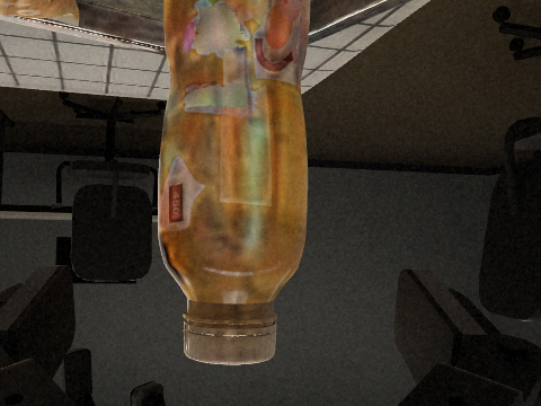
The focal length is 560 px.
Q1. Is it the surface at (27, 281) or the yellow tea bottle at (242, 74) that's closer to the camera?
A1. the surface at (27, 281)

Q2. Which of the surface at (28, 0) or the surface at (153, 88) is the shorter distance from the camera?
A2. the surface at (28, 0)

Q3. Quick one: how much further out is the surface at (539, 254) than the surface at (168, 8)?
A3. about 160.4 cm

